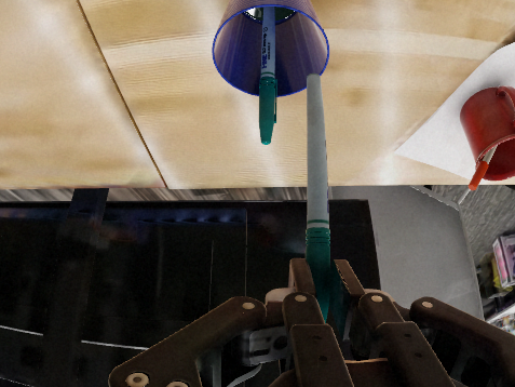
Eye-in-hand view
I want to know the distance between the gripper fingertips and the red mug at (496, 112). Answer: about 31.6 cm
How far to go forward till I'm level with the marker at (313, 181)? Answer: about 1.8 cm
Seen from my wrist camera, is the marker at (313, 181) above or below my line, and how far? Answer: up: 4.1 cm
